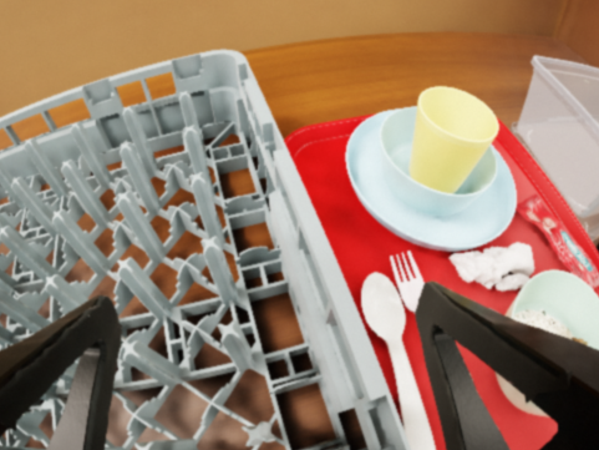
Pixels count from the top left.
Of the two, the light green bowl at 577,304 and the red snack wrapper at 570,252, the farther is the red snack wrapper.
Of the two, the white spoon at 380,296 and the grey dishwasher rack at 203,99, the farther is the grey dishwasher rack.
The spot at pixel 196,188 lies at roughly 21.7 cm from the camera.
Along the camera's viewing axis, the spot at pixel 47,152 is 30.3 cm out.
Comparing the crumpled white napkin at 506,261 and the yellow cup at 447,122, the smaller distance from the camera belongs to the crumpled white napkin.
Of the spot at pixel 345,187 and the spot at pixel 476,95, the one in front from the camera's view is the spot at pixel 345,187.
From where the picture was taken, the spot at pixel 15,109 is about 40.6 cm away.
